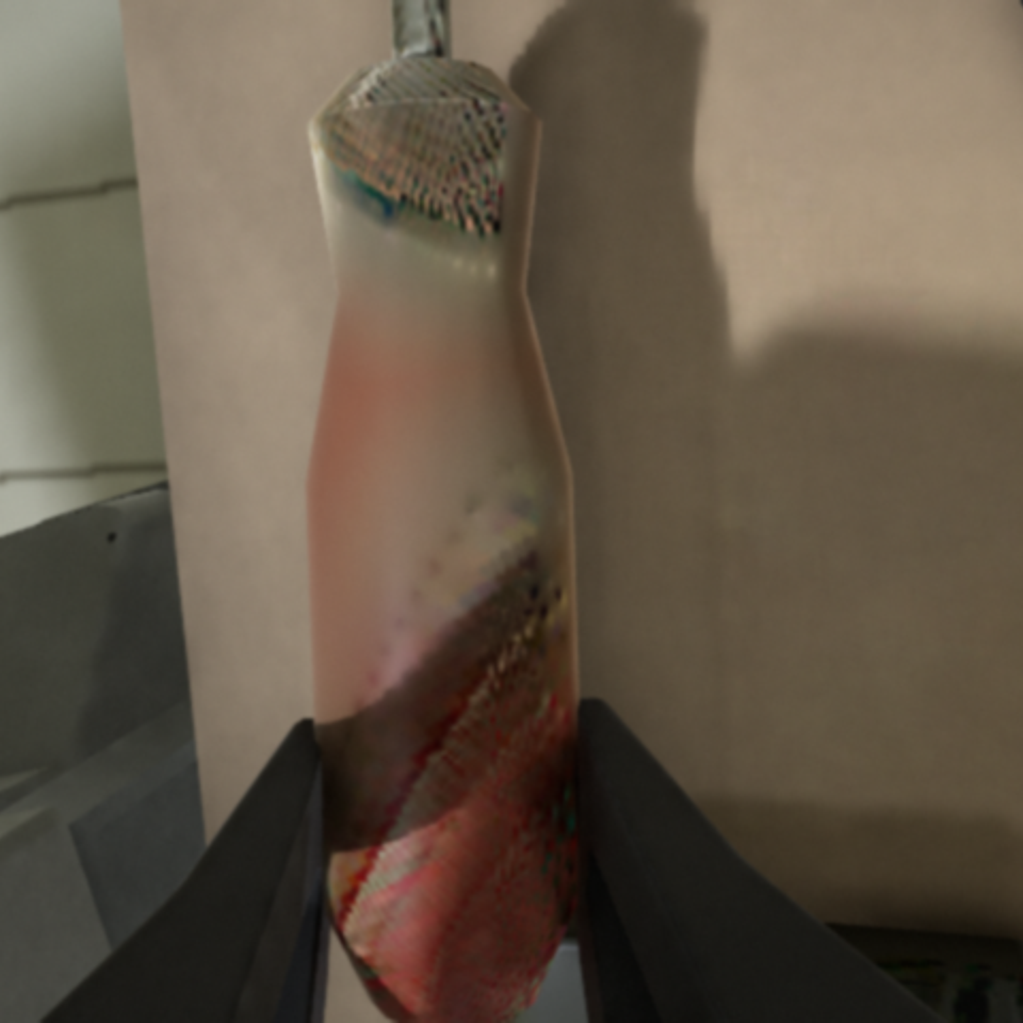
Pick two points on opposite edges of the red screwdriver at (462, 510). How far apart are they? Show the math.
Actual span ≈ 2.5 cm
Edges: (307, 516), (573, 507)
Apparent span = sqrt((573 - 307)^2 + (516 - 507)^2) = 266 px
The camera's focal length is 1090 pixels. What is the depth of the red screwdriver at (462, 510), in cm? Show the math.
Distance from the camera = focal length * actual span / apparent span = 1090 * 2.5 / 266 = 10.2 cm
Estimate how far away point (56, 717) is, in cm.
93.0
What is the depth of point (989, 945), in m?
0.130
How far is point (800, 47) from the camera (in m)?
0.122
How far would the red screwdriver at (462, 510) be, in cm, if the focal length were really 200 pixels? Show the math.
Distance from the camera = focal length * actual span / apparent span = 200 * 2.5 / 266 = 1.9 cm
